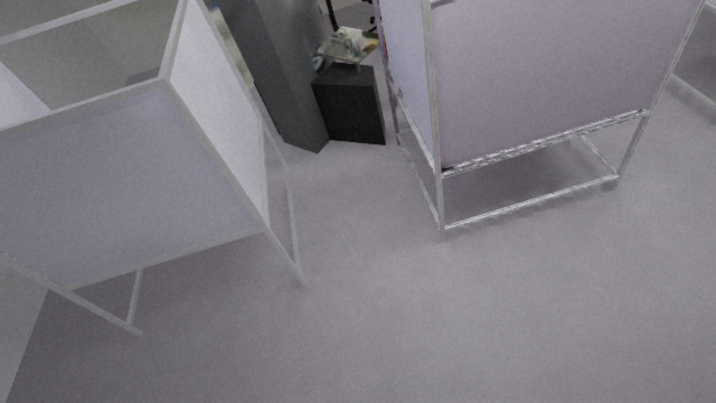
Prompt: Find the distance between the spot at <584, 102> and the camera. Report lengths in m.
Response: 2.01 metres from the camera.

Prompt: How far is the spot at <424, 111> away from the spot at <363, 123>? Report lengths in m.
Response: Around 1.29 metres, point to point.

Prompt: Work out how far the spot at <363, 123> is from the camera's viewpoint. Report lengths in m.
Response: I'd estimate 3.33 metres.

Prompt: What's the distance from my viewpoint to the spot at <525, 87>? Report lengths in m.
Response: Roughly 1.85 metres from the viewpoint.

Prompt: From this vantage point, how far off is the spot at <487, 104>? Report lengths in m.
Response: About 1.88 metres from the camera.

Prompt: I'd like to know the distance between the spot at <672, 57> and the spot at <584, 102>. Report lengths in m.
Response: Around 0.44 metres.

